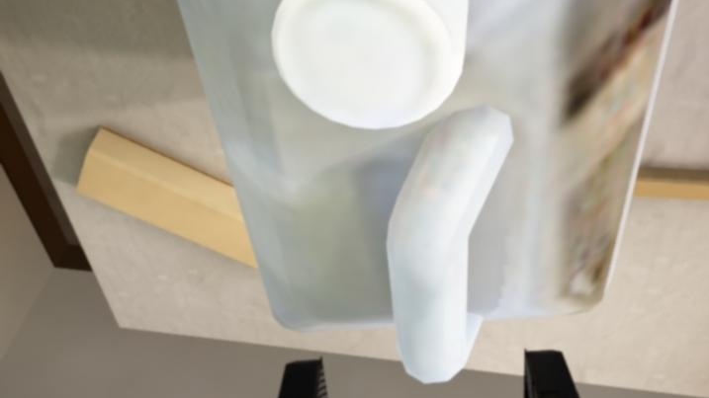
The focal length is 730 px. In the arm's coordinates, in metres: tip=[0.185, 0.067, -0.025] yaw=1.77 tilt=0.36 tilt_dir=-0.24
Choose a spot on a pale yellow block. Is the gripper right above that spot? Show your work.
Pale yellow block: pixel (141, 170)
Spot straight below the gripper: (433, 294)
Offset right in the picture ~ -0.218 m
Offset up in the picture ~ -0.167 m (measured in the arm's xy plane; from this camera angle, the point appears above the landing spot)
Picture right, in the arm's axes = (cos(yaw), sin(yaw)) = (cos(1.77), sin(1.77)) = (-0.198, 0.980)
Picture up, in the arm's axes = (-sin(yaw), cos(yaw)) = (-0.980, -0.198)
Move = offset right * picture right + offset up * picture up = -0.218 * (-0.198, 0.980) + (-0.167) * (-0.980, -0.198) = (0.207, -0.181) m
Goal = tip + move = (0.185, 0.067) + (0.207, -0.181) = (0.392, -0.114) m
Length of the move = sqrt(0.207**2 + (-0.181)**2) = 0.275 m
Lined up (within 0.02 m)? 0.275 >= 0.02, so no
